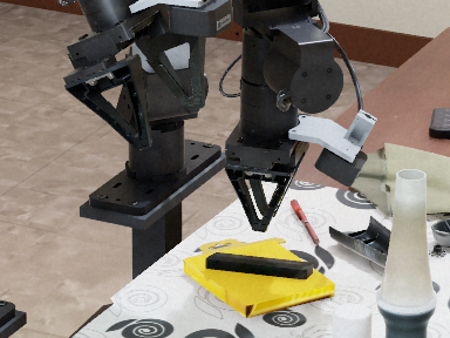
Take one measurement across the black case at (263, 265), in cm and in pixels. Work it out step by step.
Real span ≈ 10.9 cm
Opposite edges: (205, 259), (312, 271)
Span in the image = √((312 - 205)² + (271 - 259)²) = 108 px
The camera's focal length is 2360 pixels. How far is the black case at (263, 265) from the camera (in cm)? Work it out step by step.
Depth = focal length × real span / span in the image = 2360 × 10.9 / 108 = 238.2 cm
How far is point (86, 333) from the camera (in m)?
2.281
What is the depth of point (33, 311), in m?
4.181
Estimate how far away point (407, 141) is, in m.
2.736
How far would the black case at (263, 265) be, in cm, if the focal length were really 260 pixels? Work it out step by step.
Depth = focal length × real span / span in the image = 260 × 10.9 / 108 = 26.2 cm
